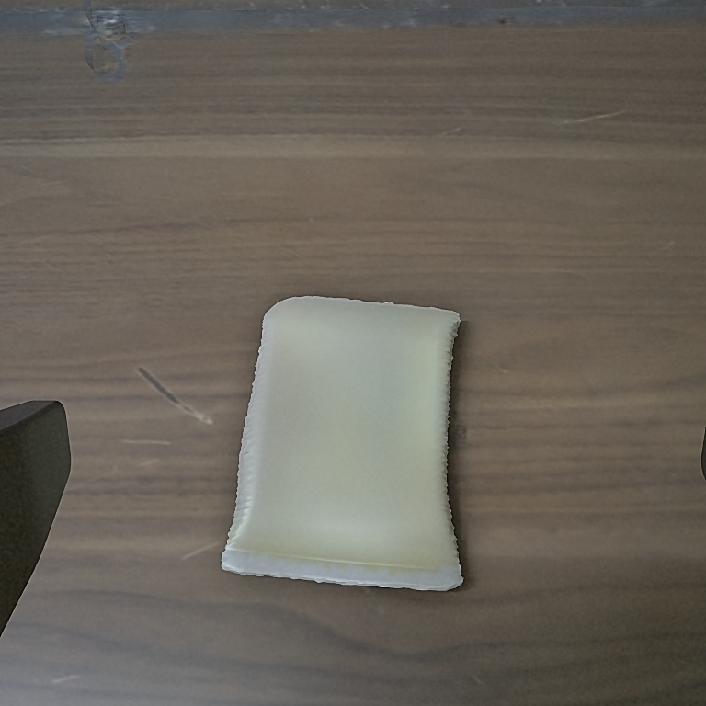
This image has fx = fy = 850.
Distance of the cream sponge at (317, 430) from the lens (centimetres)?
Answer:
30.5
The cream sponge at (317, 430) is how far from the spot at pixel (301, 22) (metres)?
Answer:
0.216
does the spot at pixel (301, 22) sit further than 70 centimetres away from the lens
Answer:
no
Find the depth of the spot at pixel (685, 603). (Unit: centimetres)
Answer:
29.3
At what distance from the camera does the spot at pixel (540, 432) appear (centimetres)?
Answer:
32.0
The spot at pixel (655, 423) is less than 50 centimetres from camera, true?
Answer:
yes
